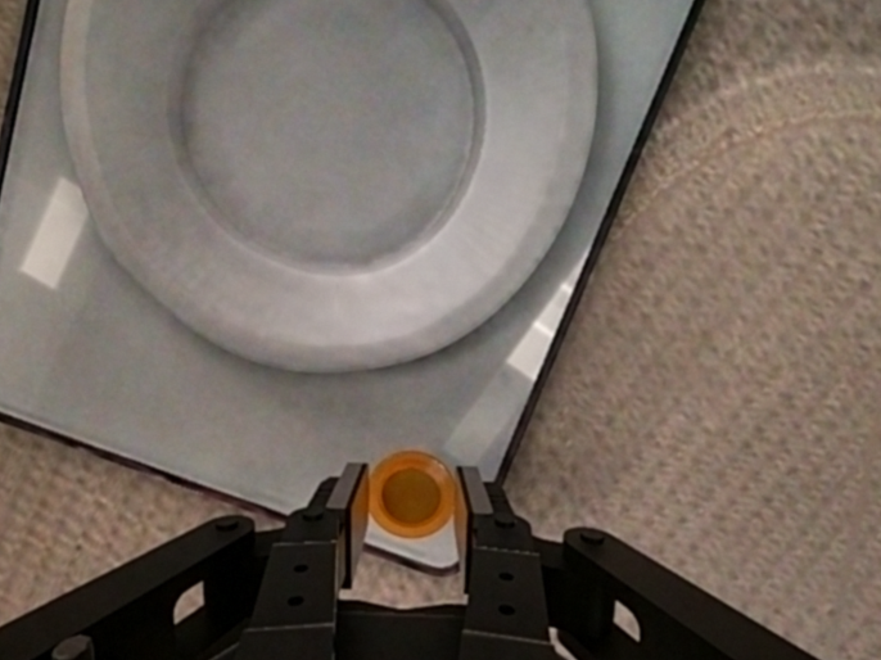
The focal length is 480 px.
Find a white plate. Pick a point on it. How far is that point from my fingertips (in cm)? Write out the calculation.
Where the fingertips would meet: pixel (411, 501), depth ≈ 15.2 cm
White plate: pixel (447, 96), depth ≈ 17.4 cm
Forward = object depth − fingertip depth = 17.4 − 15.2 = 2.2 cm
Right of the fingertips ≈ 1.3 cm
Down from the fingertips ≈ -14.0 cm
Straight-line distance = √(forward² + right² + down²) = √(2.2² + 1.3² + (-14.0)²) = 14.2 cm
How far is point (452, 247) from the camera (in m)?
0.175
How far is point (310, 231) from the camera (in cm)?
18.4
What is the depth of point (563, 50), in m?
0.156
